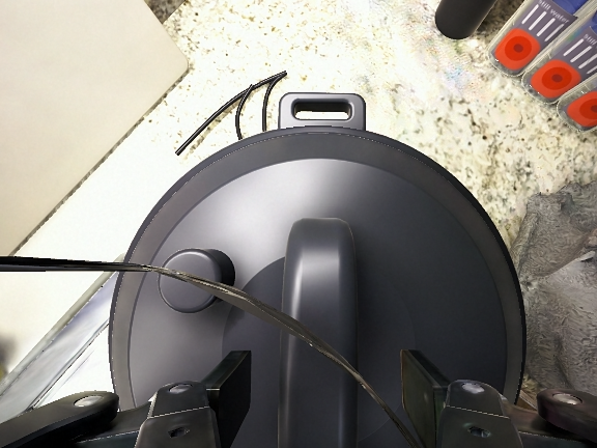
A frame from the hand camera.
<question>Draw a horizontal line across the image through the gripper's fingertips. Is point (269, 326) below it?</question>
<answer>no</answer>
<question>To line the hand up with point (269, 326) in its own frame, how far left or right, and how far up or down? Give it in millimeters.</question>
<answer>29 millimeters to the left, 11 millimeters up</answer>
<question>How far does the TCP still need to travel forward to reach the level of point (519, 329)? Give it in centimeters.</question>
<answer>6.7 centimeters</answer>
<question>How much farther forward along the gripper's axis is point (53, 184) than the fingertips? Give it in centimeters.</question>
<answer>24.7 centimeters</answer>
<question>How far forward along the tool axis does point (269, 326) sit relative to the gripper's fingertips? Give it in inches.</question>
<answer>1.3 inches</answer>
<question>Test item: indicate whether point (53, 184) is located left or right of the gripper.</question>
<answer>left</answer>
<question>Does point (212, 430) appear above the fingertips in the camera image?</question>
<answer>no</answer>
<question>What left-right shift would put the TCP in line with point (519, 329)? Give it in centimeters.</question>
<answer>12.1 centimeters to the right</answer>
